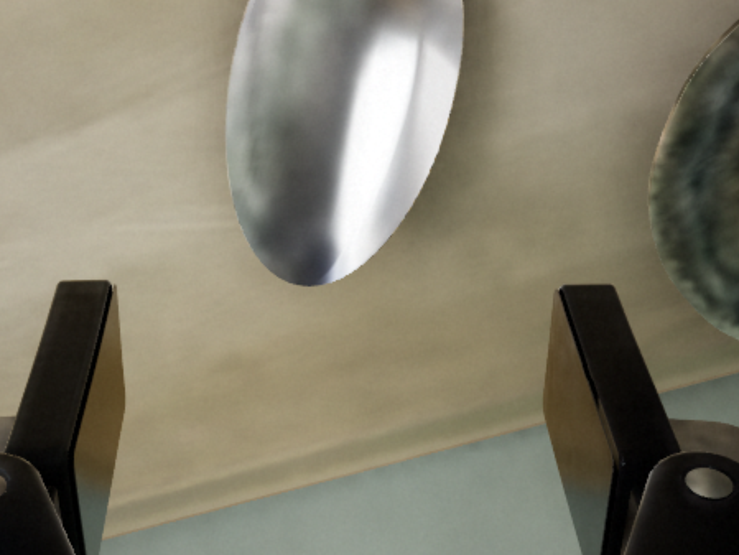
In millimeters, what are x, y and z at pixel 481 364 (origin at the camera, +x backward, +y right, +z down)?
(-276, 24, 19)

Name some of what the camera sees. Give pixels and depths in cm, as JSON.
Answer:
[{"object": "spoon", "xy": [346, 140], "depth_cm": 22.1}]

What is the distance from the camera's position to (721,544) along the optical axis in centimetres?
12.0

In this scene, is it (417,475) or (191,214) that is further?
(417,475)

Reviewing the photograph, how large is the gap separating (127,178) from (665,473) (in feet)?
0.46

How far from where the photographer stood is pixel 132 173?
0.24 metres

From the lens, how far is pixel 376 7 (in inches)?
8.43

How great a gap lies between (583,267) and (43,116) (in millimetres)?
112

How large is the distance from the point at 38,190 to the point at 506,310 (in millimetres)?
99

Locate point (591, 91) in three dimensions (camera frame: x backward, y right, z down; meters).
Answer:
(-0.231, 0.040, -0.034)

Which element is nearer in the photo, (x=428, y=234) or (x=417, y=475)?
(x=428, y=234)

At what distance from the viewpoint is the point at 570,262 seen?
25.8 cm

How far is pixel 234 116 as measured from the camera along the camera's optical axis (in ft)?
0.69

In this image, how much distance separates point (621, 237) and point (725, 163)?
0.133 ft

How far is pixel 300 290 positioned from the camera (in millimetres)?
259

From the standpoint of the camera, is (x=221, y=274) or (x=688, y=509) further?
(x=221, y=274)

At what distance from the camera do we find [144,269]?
0.25m

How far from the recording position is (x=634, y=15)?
0.726ft
